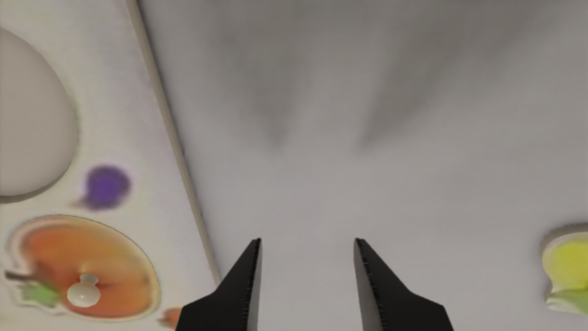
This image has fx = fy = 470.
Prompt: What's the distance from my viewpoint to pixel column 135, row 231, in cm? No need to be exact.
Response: approx. 16cm

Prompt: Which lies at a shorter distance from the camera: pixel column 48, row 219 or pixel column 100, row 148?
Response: pixel column 100, row 148

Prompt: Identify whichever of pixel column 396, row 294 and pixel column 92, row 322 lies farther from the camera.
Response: pixel column 92, row 322

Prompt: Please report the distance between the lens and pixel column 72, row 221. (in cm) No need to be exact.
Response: approx. 16cm

